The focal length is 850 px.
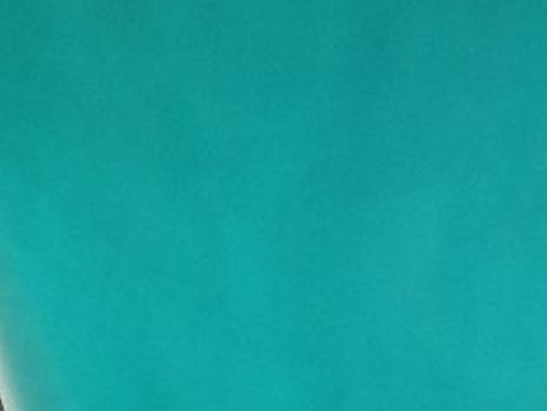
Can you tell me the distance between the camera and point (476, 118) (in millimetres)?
57

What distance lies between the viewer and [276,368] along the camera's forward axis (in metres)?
0.066

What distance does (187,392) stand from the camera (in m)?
0.068

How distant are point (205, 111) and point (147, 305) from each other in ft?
0.057

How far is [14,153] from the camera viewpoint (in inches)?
2.60

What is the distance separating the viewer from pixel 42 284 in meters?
0.071

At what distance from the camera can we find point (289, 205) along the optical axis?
60mm

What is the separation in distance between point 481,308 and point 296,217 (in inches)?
0.65

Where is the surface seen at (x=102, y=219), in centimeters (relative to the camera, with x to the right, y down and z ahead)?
(-1.3, 0.1, 6.4)

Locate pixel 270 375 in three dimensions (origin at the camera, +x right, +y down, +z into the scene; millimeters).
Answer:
(0, 13, 66)

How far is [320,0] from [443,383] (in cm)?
3.2

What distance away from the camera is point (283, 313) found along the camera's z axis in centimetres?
6.4

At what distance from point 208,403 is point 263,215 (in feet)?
0.057

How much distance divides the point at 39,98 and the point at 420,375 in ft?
0.116

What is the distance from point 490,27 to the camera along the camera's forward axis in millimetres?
53

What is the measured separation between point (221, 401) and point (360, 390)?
0.011 meters

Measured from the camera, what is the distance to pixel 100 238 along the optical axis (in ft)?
0.214

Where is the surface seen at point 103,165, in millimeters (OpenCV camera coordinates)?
(-12, -3, 62)
